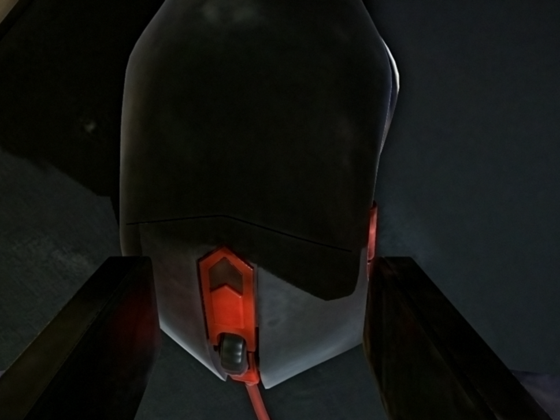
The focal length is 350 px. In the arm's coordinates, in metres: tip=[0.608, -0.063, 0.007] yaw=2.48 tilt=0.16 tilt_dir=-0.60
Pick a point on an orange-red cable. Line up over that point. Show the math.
Orange-red cable: pixel (256, 400)
Where the gripper would land: (266, 278)
Error right in the image ≈ -0.008 m
Error up in the image ≈ -0.070 m
Image right, in the arm's axes = (cos(yaw), sin(yaw)) = (cos(2.48), sin(2.48)) = (-0.789, 0.614)
Image up, in the arm's axes = (-sin(yaw), cos(yaw)) = (-0.614, -0.789)
Move = error right × image right + error up × image up = -0.008 × (-0.789, 0.614) + (-0.070) × (-0.614, -0.789) = (0.049, 0.050) m
Target = tip + move = (0.608, -0.063) + (0.049, 0.050) = (0.657, -0.013) m
Distance to move = √(0.049² + 0.050²) = 0.070 m
Already lined up (within 0.02 m)? 0.070 ≥ 0.02, so no
